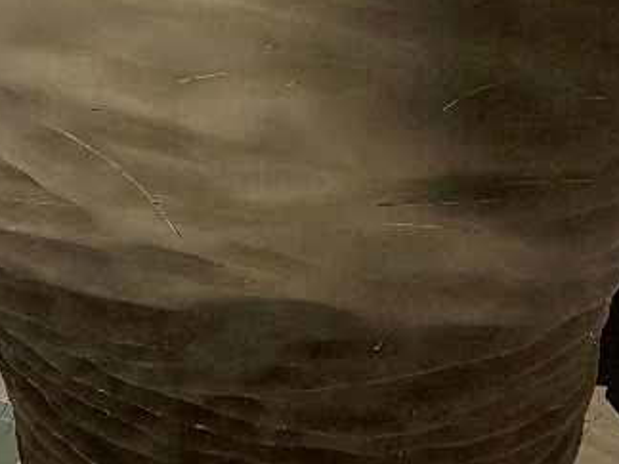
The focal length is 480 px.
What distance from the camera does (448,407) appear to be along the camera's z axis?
1.23 inches

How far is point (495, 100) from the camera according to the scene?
0.071 ft

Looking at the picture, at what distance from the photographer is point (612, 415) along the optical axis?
12.0 centimetres

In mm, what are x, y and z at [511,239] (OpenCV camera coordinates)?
(11, 0, 25)

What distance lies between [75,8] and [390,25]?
1.4 centimetres

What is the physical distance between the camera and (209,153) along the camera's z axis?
22 millimetres

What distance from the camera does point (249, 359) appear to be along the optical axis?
27 mm

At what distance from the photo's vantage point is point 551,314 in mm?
29

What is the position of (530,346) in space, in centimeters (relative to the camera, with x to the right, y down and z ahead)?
(1.5, 0.8, 3.3)

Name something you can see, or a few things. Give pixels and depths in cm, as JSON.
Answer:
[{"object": "brown twine spool", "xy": [388, 230], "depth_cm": 2.3}]

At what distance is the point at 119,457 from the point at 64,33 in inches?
1.14

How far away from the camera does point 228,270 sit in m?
0.025

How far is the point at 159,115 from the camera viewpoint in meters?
0.021
